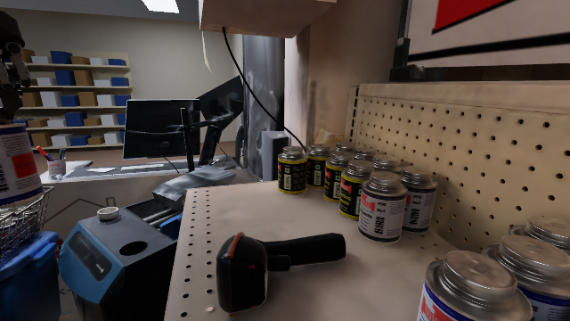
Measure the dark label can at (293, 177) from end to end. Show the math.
True size ≈ 10.7 cm
Endpoints: (293, 146), (293, 195)
Apparent size = 195 − 146 = 49 px
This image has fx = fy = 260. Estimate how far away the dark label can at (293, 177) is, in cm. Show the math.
Depth = focal length × true size ÷ apparent size = 260 × 10.7 ÷ 49 = 56.8 cm
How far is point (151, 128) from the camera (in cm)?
167.5
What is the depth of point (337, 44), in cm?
66.4
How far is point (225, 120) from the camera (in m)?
1.811
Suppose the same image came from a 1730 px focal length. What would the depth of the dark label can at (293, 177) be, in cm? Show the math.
Depth = focal length × true size ÷ apparent size = 1730 × 10.7 ÷ 49 = 377.8 cm
